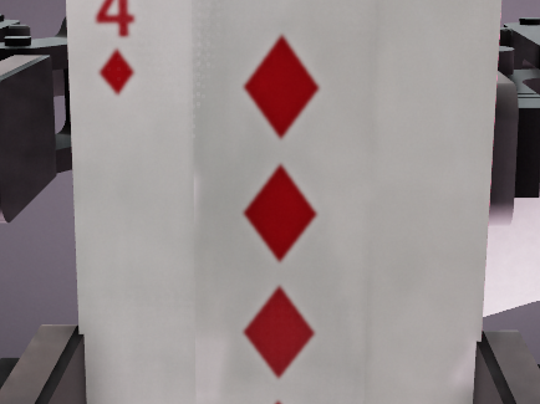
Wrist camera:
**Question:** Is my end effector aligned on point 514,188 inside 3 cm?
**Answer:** No.

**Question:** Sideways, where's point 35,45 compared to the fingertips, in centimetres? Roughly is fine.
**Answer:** 5 left

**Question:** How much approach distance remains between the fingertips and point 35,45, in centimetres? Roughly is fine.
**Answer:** 6

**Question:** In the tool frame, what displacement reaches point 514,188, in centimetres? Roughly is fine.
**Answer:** 3 right / 3 up / 1 forward

